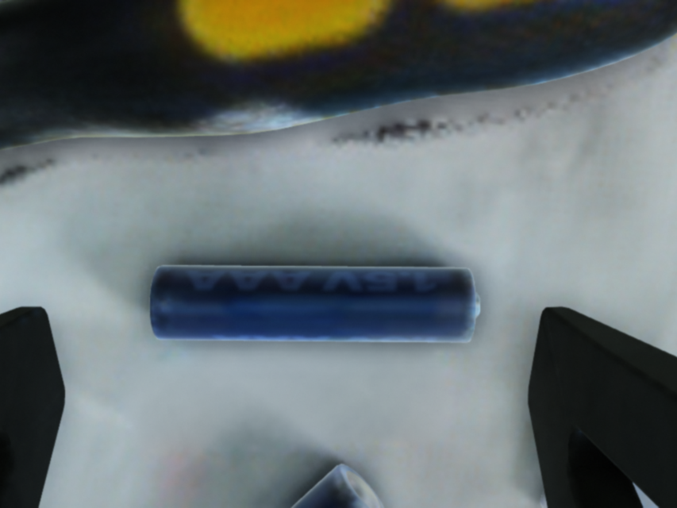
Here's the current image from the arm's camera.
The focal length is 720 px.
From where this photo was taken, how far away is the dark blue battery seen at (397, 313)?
The depth is 3.7 inches.
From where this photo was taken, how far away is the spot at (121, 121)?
The depth is 3.4 inches.
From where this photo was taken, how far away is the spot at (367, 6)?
The depth is 3.0 inches.
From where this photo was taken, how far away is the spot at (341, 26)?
The depth is 3.1 inches.
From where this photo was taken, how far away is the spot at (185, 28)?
The depth is 3.1 inches.
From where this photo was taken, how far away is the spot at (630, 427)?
The depth is 2.4 inches.
